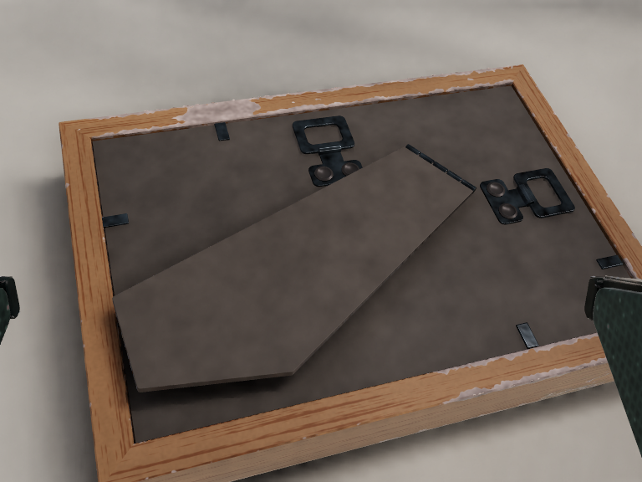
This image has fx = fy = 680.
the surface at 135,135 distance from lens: 22.5 cm
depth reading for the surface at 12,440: 18.8 cm
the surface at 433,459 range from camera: 19.7 cm
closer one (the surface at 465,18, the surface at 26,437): the surface at 26,437
